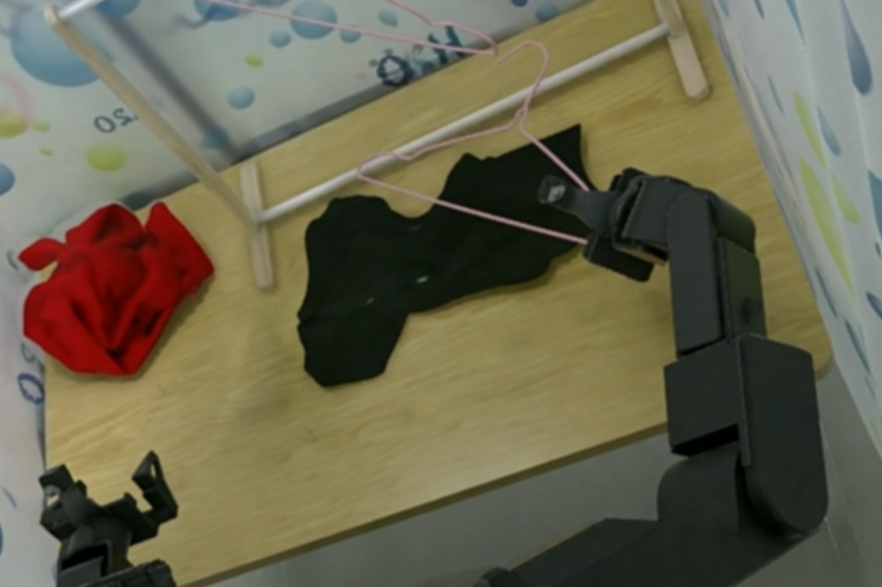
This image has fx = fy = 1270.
[INFO] estimated width of the red shirt at [109, 308]: 0.27 m
[INFO] the red shirt at [109, 308] camera depth: 1.69 m
